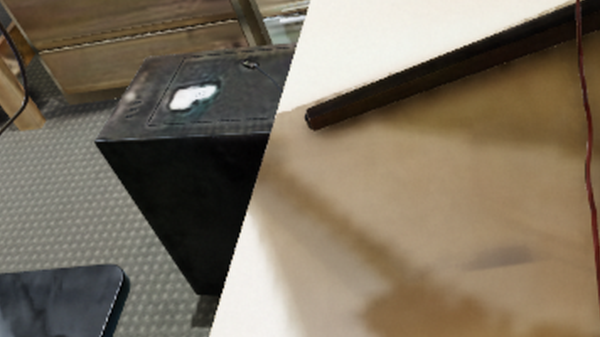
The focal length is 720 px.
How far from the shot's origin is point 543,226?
442mm

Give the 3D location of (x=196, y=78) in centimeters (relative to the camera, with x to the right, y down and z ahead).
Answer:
(-18.0, -15.7, 127.1)

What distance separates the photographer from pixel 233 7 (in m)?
1.887

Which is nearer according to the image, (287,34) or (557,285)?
(557,285)

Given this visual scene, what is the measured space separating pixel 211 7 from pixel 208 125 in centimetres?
81.4

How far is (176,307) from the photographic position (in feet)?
5.001

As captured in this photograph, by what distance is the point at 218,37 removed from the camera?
1.956 m

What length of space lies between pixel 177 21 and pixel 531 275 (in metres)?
1.653

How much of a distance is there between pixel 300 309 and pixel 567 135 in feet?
0.719

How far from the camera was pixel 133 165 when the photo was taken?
48.93 inches

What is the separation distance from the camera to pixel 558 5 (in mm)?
600

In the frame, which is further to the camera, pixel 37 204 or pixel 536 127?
pixel 37 204

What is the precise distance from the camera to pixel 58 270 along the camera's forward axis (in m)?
0.594

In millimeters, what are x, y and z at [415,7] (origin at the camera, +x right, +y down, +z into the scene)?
(107, -148, 663)

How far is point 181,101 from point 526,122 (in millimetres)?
809

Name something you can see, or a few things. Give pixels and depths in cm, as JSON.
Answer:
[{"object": "mouse cable", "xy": [597, 267], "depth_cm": 37.3}]

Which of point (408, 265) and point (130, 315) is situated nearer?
point (408, 265)

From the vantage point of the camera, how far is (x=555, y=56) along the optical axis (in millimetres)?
555
